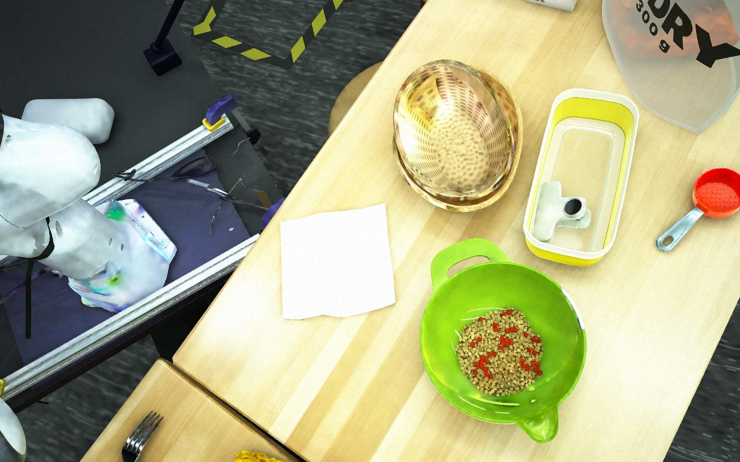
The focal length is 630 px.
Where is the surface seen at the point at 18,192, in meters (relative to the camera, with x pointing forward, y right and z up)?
(0.783, -0.434, 0.047)

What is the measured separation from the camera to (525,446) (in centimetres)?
75.6

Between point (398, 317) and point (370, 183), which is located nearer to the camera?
point (398, 317)

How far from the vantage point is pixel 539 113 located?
0.93 meters

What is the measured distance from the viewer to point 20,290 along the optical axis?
1.17 metres

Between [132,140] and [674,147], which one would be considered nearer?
[674,147]

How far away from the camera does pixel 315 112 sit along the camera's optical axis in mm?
2198

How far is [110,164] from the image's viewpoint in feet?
4.17

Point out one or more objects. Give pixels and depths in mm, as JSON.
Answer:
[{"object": "red measuring cup", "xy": [715, 181], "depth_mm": 832}, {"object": "silver fork", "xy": [125, 453], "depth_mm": 817}, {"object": "lentils", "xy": [489, 354], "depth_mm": 786}, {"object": "white napkin", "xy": [326, 246], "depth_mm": 899}, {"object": "brown wicker basket", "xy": [443, 158], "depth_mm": 910}, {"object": "green bowl", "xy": [566, 369], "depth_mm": 747}]

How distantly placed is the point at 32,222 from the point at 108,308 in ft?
1.01

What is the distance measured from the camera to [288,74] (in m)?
2.29

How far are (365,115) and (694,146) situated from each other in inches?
18.48

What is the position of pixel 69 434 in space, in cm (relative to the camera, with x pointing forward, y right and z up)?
(188.4, -89.2, -60.5)

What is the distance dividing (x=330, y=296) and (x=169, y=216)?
0.46m

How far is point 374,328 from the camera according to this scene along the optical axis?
84.4 centimetres

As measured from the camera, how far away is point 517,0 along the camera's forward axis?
1.02 metres

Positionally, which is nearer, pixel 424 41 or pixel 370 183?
pixel 370 183

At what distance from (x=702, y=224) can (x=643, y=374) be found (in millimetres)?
216
